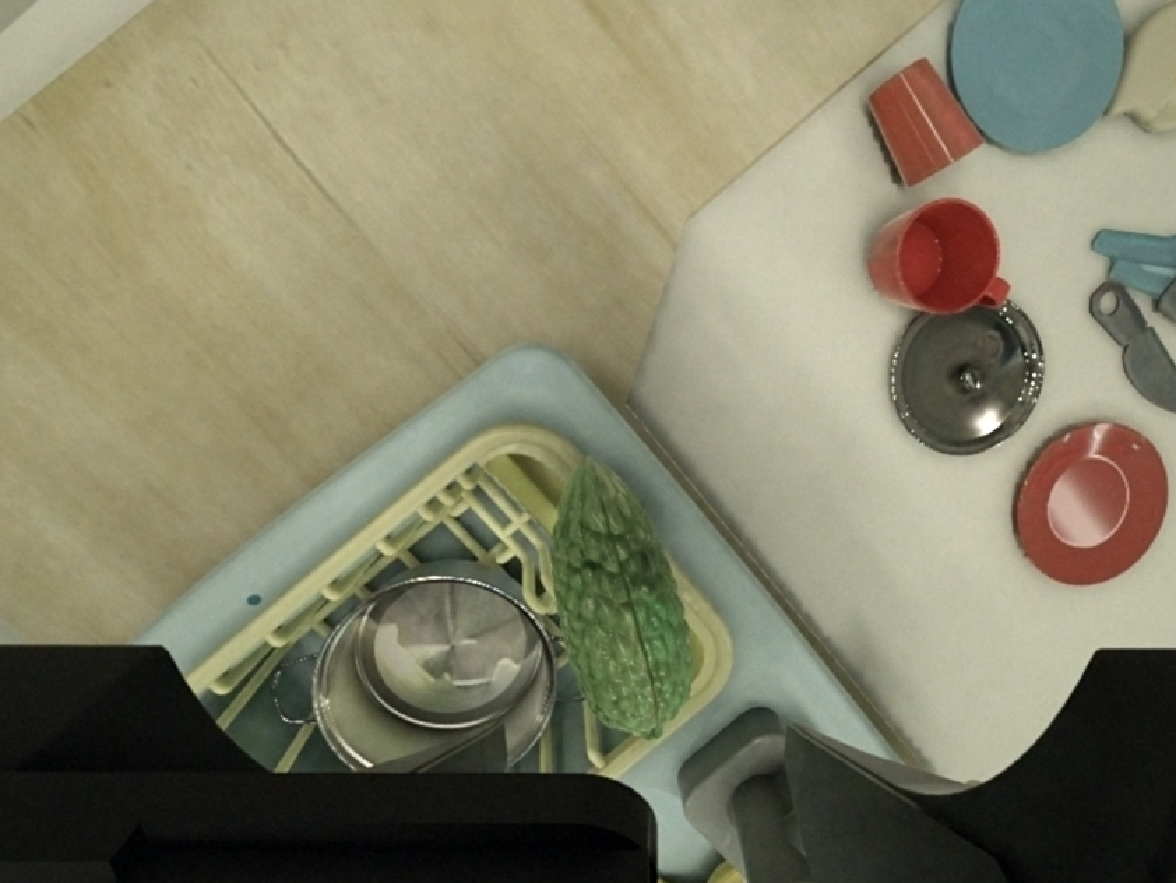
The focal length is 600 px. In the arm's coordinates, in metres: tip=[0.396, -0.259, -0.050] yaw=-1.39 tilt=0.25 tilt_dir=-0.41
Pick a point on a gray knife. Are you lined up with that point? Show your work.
Gray knife: pixel (1151, 355)
Going straight down, the gripper lands at: (627, 631)
Offset right in the picture: about 0.338 m
Offset up in the picture: about 0.070 m
Picture right, in the arm's axes = (cos(yaw), sin(yaw)) = (cos(-1.39), sin(-1.39)) = (0.180, -0.984)
Picture up, in the arm's axes = (-sin(yaw), cos(yaw)) = (0.984, 0.180)
Move = offset right * picture right + offset up * picture up = 0.338 * (0.180, -0.984) + 0.070 * (0.984, 0.180) = (0.130, -0.320) m
New position = tip + move = (0.396, -0.259) + (0.130, -0.320) = (0.526, -0.579) m
Length of the move = sqrt(0.130^2 + (-0.320)^2) = 0.345 m
Lined up (within 0.02 m)? 0.345 >= 0.02, so no
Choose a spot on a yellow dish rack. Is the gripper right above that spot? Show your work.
Yellow dish rack: pixel (518, 460)
Going straight down, the gripper lands at: (627, 631)
Offset right in the picture: about -0.040 m
Offset up in the picture: about 0.033 m
Picture right, in the arm's axes = (cos(yaw), sin(yaw)) = (cos(-1.39), sin(-1.39)) = (0.180, -0.984)
Picture up, in the arm's axes = (-sin(yaw), cos(yaw)) = (0.984, 0.180)
Move = offset right * picture right + offset up * picture up = -0.040 * (0.180, -0.984) + 0.033 * (0.984, 0.180) = (0.025, 0.045) m
New position = tip + move = (0.396, -0.259) + (0.025, 0.045) = (0.421, -0.214) m
Length of the move = sqrt(0.025^2 + 0.045^2) = 0.051 m
Lined up (within 0.02 m)? 0.051 >= 0.02, so no
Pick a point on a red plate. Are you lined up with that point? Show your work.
Red plate: pixel (1081, 538)
Going straight down, the gripper lands at: (627, 631)
Offset right in the picture: about 0.303 m
Offset up in the picture: about -0.046 m (measured parallel to the ground, though from here the point appears above the landing spot)
Picture right, in the arm's axes = (cos(yaw), sin(yaw)) = (cos(-1.39), sin(-1.39)) = (0.180, -0.984)
Picture up, in the arm's axes = (-sin(yaw), cos(yaw)) = (0.984, 0.180)
Move = offset right * picture right + offset up * picture up = 0.303 * (0.180, -0.984) + (-0.046) * (0.984, 0.180) = (0.009, -0.306) m
New position = tip + move = (0.396, -0.259) + (0.009, -0.306) = (0.405, -0.565) m
Length of the move = sqrt(0.009^2 + (-0.306)^2) = 0.306 m
Lined up (within 0.02 m)? 0.306 >= 0.02, so no
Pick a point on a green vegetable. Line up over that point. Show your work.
Green vegetable: pixel (644, 657)
Going straight down, the gripper lands at: (627, 631)
Offset right in the picture: about 0.005 m
Offset up in the picture: about -0.009 m
Picture right, in the arm's axes = (cos(yaw), sin(yaw)) = (cos(-1.39), sin(-1.39)) = (0.180, -0.984)
Picture up, in the arm's axes = (-sin(yaw), cos(yaw)) = (0.984, 0.180)
Move = offset right * picture right + offset up * picture up = 0.005 * (0.180, -0.984) + (-0.009) * (0.984, 0.180) = (-0.008, -0.007) m
New position = tip + move = (0.396, -0.259) + (-0.008, -0.007) = (0.388, -0.266) m
Length of the move = sqrt((-0.008)^2 + (-0.007)^2) = 0.011 m
Lined up before the move (within 0.02 m)? 0.011 < 0.02, so yes
